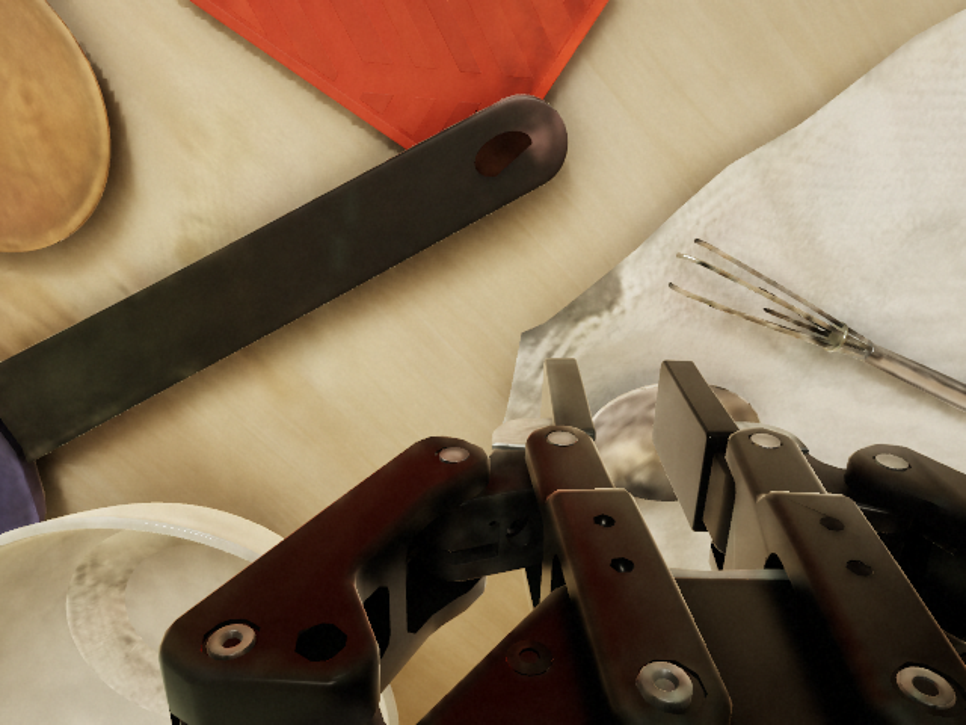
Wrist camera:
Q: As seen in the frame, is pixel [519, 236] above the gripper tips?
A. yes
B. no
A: A
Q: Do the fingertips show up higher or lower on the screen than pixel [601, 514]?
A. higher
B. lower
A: A
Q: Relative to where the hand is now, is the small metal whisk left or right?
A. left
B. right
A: B
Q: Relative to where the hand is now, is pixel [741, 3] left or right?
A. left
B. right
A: B
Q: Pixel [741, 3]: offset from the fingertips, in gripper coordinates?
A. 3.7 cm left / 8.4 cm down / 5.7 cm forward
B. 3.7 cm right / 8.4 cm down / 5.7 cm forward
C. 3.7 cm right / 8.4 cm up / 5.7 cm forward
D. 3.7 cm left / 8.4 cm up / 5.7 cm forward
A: C
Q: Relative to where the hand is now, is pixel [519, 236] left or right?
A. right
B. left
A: B
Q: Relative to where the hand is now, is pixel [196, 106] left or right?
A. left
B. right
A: A
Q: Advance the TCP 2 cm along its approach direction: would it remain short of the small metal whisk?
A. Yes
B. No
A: A
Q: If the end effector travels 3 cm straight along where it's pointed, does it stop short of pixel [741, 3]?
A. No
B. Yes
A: B
